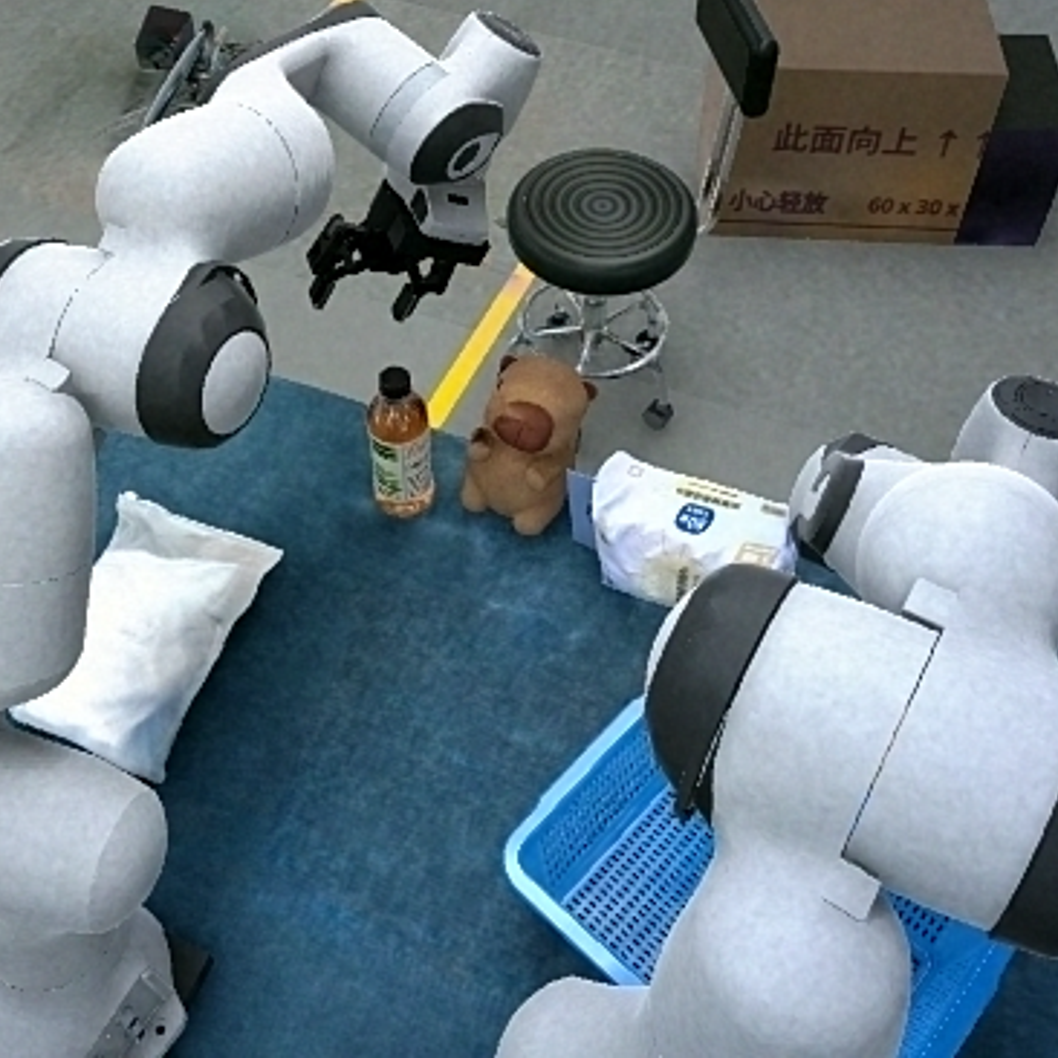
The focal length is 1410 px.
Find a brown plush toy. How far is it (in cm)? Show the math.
Location: (521, 420)
Endpoints: (480, 427), (574, 459)
Apparent span = √((574 - 480)² + (459 - 427)²) = 99 px
Real span ≈ 10.4 cm
Depth = focal length · real span / apparent span = 1410 · 10.4 / 99 = 148.1 cm
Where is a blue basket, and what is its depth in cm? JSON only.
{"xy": [605, 750], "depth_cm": 121.9}
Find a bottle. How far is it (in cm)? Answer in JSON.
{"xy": [411, 478], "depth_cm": 145.9}
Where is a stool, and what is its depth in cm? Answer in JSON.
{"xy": [605, 221], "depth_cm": 225.0}
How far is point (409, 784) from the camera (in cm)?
131.7
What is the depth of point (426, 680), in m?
1.389
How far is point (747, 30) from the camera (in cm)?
196.4
